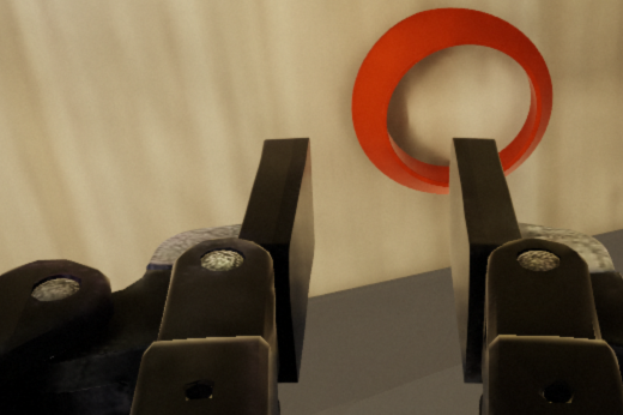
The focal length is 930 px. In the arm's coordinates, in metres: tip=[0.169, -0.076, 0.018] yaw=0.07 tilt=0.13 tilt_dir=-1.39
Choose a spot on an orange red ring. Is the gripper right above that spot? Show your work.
Orange red ring: pixel (385, 78)
Spot straight below the gripper: (376, 84)
Offset right in the image ≈ 0.002 m
Offset up in the image ≈ 0.002 m
Image right, in the arm's axes = (cos(yaw), sin(yaw)) = (cos(0.07), sin(0.07)) = (0.998, 0.070)
Image up, in the arm's axes = (-sin(yaw), cos(yaw)) = (-0.070, 0.998)
Move = offset right × image right + offset up × image up = 0.002 × (0.998, 0.070) + 0.002 × (-0.070, 0.998) = (0.002, 0.002) m
Target = tip + move = (0.169, -0.076) + (0.002, 0.002) = (0.171, -0.074) m
Distance to move = √(0.002² + 0.002²) = 0.003 m
Lined up (within 0.02 m)? 0.003 < 0.02, so yes
